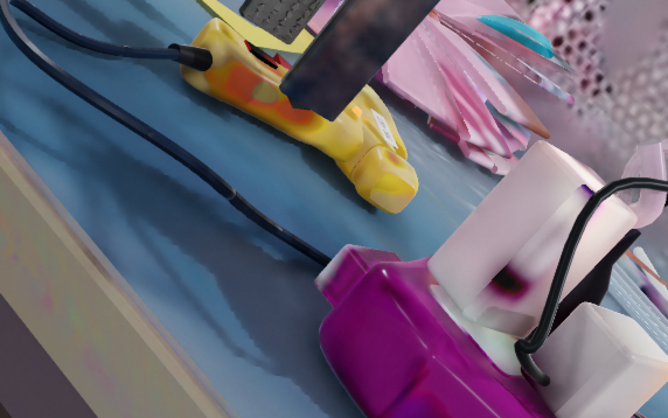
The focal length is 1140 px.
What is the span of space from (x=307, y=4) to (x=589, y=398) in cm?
22.6

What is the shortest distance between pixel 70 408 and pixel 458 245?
0.113 m

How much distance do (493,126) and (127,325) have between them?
0.424 metres

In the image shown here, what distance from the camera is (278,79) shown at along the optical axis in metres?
0.434

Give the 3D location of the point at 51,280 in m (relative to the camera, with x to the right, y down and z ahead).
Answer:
(-0.069, 0.018, 0.281)

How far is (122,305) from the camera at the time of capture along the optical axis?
10.73 inches

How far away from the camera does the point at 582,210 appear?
29.6 cm

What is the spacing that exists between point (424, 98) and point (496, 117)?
0.287 feet

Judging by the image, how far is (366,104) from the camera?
491mm

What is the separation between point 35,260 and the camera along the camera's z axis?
0.283m

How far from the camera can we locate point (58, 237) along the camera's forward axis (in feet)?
0.919

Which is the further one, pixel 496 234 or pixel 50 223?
pixel 496 234

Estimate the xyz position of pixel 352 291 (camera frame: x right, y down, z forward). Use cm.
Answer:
(0.5, 2.3, 31.5)

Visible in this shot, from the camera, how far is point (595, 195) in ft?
0.977

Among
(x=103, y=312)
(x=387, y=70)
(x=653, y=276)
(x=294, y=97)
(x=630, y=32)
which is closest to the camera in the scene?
(x=103, y=312)

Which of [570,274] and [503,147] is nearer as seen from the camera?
[570,274]

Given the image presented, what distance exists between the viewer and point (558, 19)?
0.840 metres
